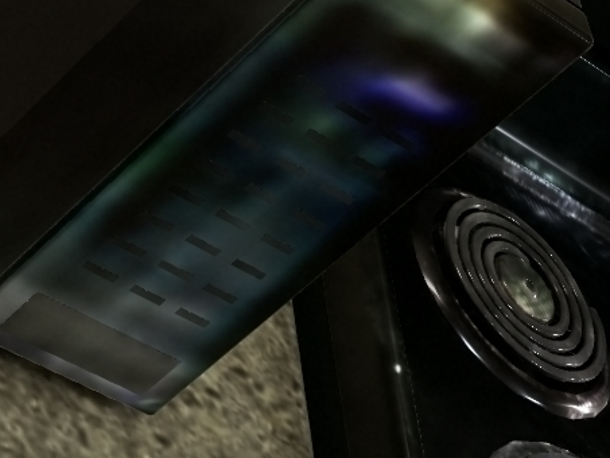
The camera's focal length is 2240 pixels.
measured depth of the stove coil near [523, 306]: 148 cm
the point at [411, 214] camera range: 148 cm
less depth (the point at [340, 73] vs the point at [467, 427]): the point at [340, 73]
